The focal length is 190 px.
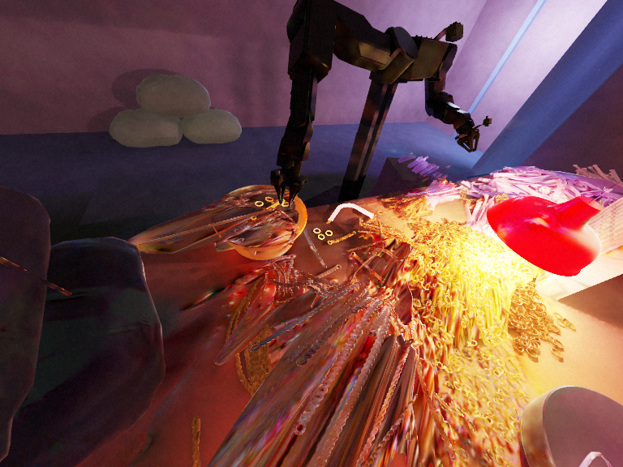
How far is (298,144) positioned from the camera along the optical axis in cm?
51.2

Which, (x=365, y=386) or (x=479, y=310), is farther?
(x=479, y=310)

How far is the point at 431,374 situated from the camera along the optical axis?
0.44 meters

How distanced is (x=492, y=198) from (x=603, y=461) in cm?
89.5

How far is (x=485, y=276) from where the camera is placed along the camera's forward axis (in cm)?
65.9

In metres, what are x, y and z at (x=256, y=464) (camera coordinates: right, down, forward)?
(-0.086, 0.361, 0.300)

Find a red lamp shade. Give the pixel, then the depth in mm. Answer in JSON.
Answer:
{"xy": [542, 243], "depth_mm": 517}

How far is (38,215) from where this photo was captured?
0.38 meters

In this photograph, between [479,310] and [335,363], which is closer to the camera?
[335,363]

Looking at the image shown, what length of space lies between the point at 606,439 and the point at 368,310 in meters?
0.64

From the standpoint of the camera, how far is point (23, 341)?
25.3cm

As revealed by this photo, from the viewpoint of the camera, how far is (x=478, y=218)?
95.3 centimetres

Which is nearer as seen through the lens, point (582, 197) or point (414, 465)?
point (414, 465)

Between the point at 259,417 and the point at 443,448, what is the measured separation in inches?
15.13

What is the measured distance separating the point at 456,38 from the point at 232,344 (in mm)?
1237

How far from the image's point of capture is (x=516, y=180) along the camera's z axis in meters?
1.08

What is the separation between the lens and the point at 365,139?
106.3cm

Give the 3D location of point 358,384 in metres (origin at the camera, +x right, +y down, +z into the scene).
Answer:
(0.086, 0.273, 0.347)
